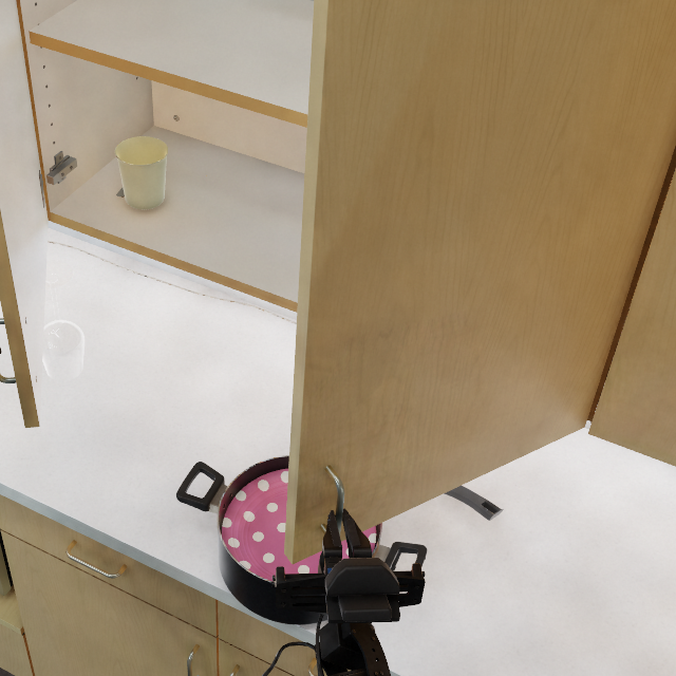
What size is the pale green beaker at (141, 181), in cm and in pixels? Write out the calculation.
Physical size ≈ 11.4 cm
Opposite edges: (141, 136), (141, 208)
Size in pixels = 208 − 136 = 72 px
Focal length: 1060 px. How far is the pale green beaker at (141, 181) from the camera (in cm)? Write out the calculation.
Depth = focal length × physical size / size in pixels = 1060 × 11.4 / 72 = 167.8 cm
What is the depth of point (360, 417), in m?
1.11
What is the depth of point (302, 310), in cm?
97.4
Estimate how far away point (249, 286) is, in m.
1.57
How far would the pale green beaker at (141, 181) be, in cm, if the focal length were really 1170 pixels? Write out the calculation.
Depth = focal length × physical size / size in pixels = 1170 × 11.4 / 72 = 185.2 cm
